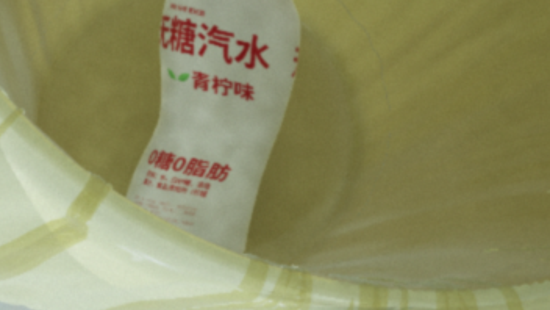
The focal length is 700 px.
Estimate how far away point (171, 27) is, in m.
0.368
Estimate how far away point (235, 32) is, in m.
0.370
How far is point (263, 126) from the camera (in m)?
0.376
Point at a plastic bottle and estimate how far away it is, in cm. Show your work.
Pixel: (221, 19)
Endpoints: (161, 56), (293, 82)
Apparent size = √((293 − 161)² + (82 − 56)²) = 135 px
True size ≈ 7.4 cm
Distance = focal length × true size ÷ apparent size = 700 × 7.4 ÷ 135 = 38.4 cm
